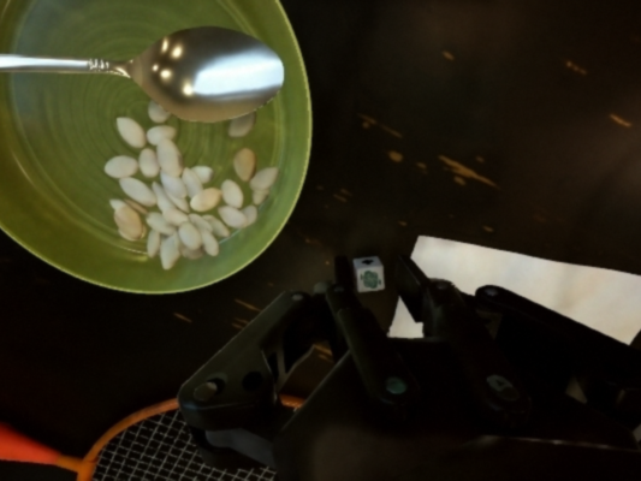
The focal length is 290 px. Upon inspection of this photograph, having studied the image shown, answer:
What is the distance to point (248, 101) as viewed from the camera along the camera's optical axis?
13.9 centimetres

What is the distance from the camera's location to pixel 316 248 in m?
0.180

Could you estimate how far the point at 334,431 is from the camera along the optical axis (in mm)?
66

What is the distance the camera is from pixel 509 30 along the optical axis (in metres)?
0.143

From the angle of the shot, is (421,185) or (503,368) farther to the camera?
(421,185)

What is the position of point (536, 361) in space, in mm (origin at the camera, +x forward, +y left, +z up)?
(103, -78, -43)

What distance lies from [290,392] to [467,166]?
0.199 metres

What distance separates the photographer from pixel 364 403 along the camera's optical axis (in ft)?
0.239

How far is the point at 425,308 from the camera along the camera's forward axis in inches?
5.18

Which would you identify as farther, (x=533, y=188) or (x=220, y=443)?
(x=533, y=188)

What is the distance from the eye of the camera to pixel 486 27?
0.142 m

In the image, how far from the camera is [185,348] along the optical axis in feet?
0.675

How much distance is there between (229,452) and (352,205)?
130 millimetres

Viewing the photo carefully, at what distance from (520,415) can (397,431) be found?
1.06 inches

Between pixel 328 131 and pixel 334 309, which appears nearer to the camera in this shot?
pixel 334 309

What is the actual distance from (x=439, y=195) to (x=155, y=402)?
0.840 feet

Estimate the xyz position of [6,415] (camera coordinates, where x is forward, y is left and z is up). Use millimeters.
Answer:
(227, 251, -140)
